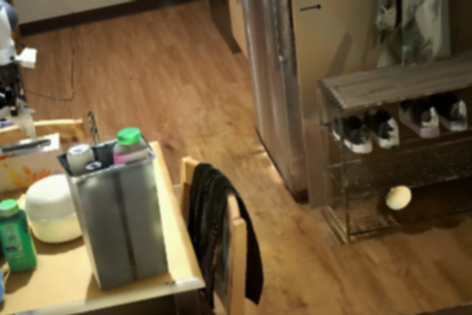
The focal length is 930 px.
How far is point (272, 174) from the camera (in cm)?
449.7
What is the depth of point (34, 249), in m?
2.629
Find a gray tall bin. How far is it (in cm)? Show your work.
Position in the image: (117, 237)
Edge pixels: (102, 143), (143, 278)
Size in the image = √((143 − 102)² + (278 − 143)²) = 141 px
Actual size ≈ 37.5 cm
Depth = focal length × actual size / size in the image = 930 × 37.5 / 141 = 247.3 cm
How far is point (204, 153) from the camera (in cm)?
481.3
